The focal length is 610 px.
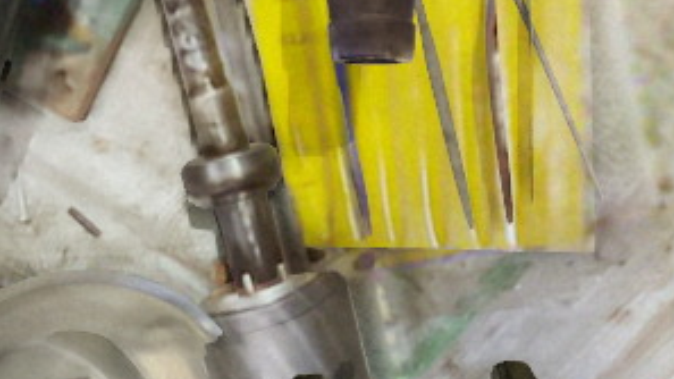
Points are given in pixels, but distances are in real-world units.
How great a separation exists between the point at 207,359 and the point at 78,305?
0.138 feet

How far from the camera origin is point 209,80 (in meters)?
0.19

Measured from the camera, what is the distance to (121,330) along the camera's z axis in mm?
212

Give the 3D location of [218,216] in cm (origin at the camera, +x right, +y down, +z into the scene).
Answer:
(-3.8, 0.9, 20.3)

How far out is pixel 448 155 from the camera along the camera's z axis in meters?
0.19

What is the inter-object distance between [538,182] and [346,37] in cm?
8.9

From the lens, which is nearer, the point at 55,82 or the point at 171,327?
the point at 171,327

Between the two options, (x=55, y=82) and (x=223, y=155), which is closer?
(x=223, y=155)

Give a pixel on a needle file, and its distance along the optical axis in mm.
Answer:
[445,125], 189 mm

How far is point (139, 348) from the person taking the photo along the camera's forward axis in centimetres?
21.9

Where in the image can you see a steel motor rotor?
(318, 323)

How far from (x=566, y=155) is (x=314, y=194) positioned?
0.09m

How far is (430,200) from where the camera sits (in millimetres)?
202

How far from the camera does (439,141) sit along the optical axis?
19.4 cm

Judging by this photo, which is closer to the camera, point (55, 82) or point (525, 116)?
point (525, 116)

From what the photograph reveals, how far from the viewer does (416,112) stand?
0.630ft

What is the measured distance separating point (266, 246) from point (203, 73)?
0.06m

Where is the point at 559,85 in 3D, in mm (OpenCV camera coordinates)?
(67, -31, 177)

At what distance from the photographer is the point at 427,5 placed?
0.589 feet
